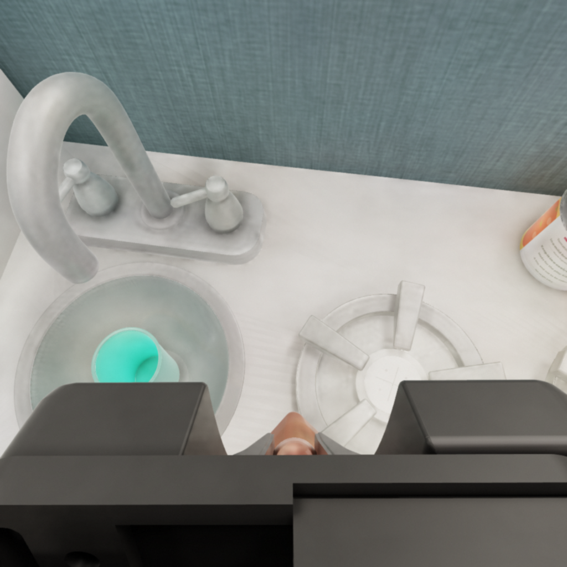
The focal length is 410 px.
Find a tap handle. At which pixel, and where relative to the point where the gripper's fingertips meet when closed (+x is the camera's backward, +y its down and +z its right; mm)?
[93, 187], offset (-140, -128, -139)

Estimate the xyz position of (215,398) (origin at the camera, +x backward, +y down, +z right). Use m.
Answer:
(-0.318, 0.088, -0.052)

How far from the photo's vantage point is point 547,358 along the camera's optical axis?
289 mm

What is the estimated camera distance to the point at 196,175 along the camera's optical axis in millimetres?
348

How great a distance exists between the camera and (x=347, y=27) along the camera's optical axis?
0.228 meters

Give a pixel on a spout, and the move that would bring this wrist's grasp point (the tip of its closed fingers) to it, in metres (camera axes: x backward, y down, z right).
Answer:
[29, 147], offset (-0.008, -0.114, -0.104)

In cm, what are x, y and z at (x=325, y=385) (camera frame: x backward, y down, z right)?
(-28.3, 7.0, 2.9)

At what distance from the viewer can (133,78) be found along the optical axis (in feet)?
0.937

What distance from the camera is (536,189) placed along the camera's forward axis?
33.2 cm

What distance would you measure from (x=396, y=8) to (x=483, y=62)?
2.43 inches

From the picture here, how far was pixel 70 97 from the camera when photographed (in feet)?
0.585

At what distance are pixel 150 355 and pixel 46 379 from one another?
7.8 centimetres

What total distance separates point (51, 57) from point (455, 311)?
33.2cm

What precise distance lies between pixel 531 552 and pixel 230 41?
27.6 centimetres

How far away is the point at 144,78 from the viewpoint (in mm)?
284

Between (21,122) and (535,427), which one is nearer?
(535,427)

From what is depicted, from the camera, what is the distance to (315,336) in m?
0.273

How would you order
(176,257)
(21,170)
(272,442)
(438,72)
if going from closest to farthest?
(272,442), (21,170), (438,72), (176,257)

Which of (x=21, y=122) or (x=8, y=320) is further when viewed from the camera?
(x=8, y=320)
